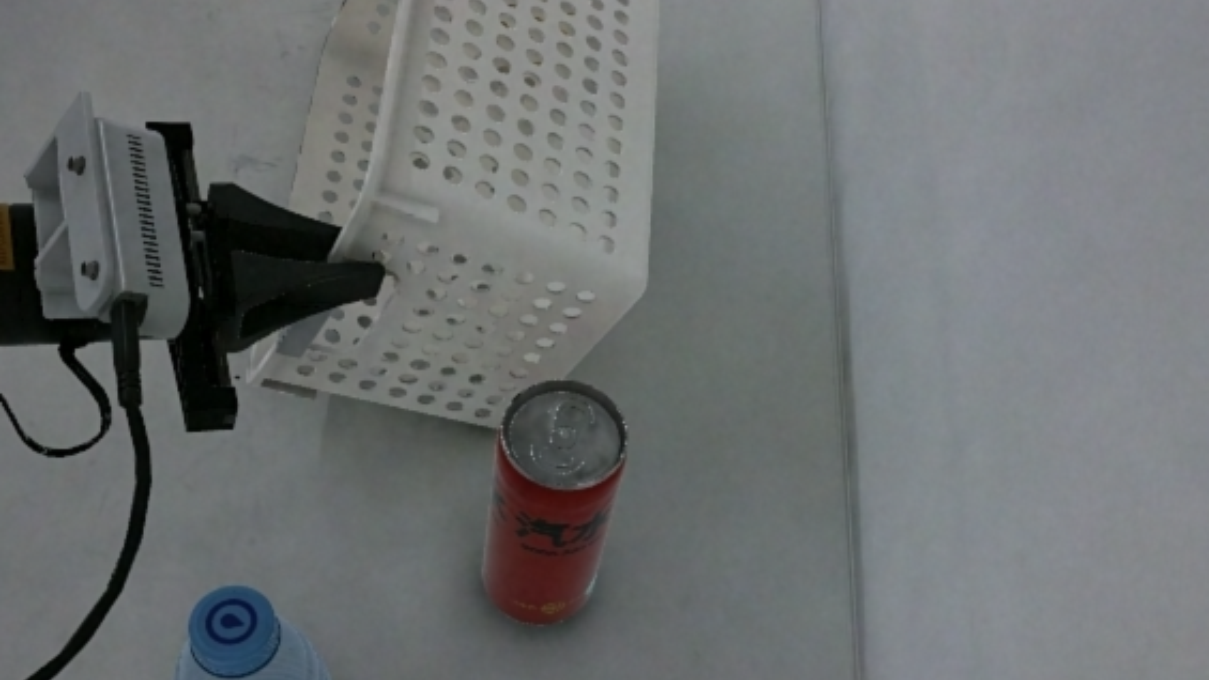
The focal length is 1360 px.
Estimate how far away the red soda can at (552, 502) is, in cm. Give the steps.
Real size ≈ 5.5 cm
Endpoints: (492, 487), (611, 517)
Size in the image = sqrt((611 - 492)^2 + (517 - 487)^2) = 123 px
Distance = focal length * real size / size in the image = 1360 * 5.5 / 123 = 60.8 cm
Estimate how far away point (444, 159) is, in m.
0.60
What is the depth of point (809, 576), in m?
0.74
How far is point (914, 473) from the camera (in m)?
0.65
